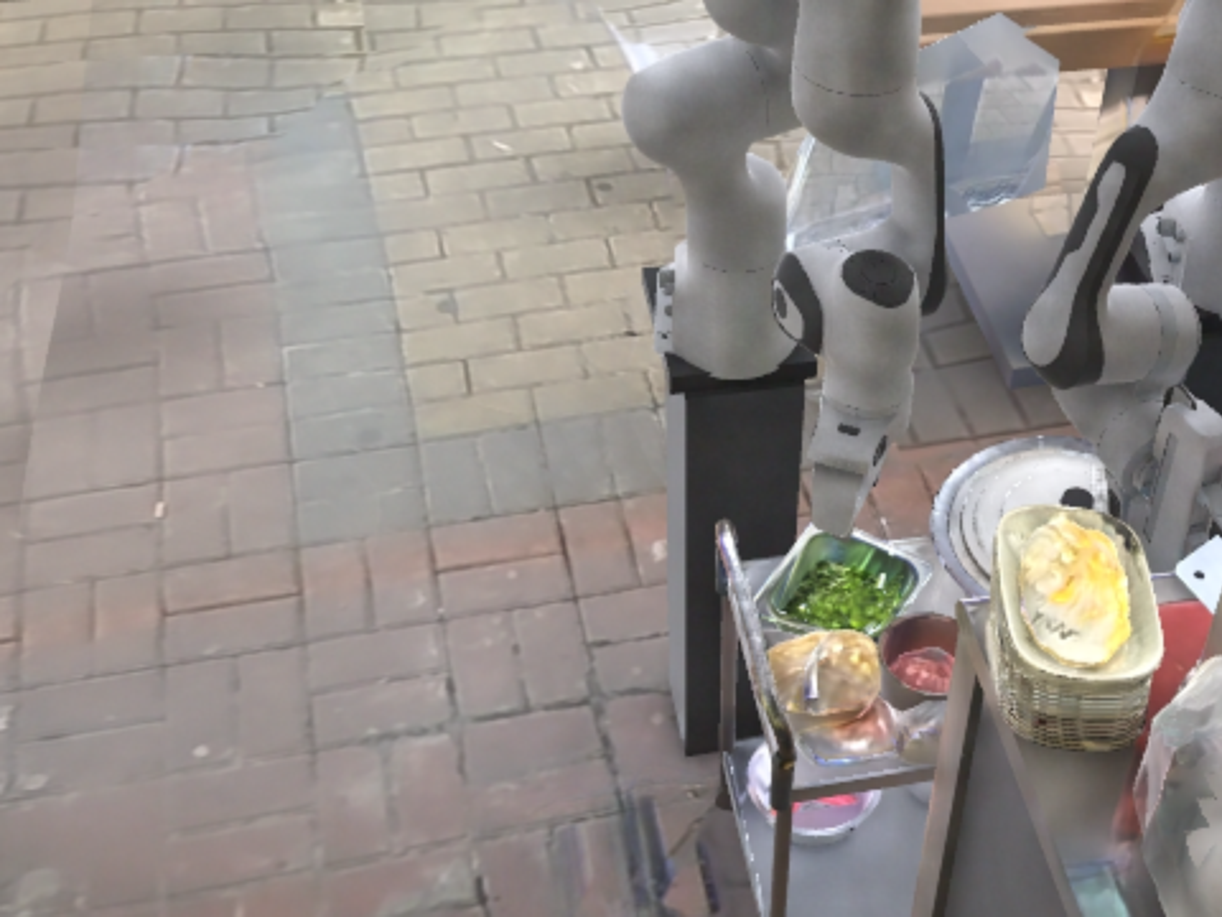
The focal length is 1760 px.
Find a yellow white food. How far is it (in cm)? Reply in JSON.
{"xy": [1083, 594], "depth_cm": 145.1}
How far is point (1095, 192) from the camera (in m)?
1.637
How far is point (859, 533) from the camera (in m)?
2.036
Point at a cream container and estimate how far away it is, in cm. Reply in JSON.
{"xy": [1134, 655], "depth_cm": 143.1}
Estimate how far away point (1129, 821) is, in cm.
142.6
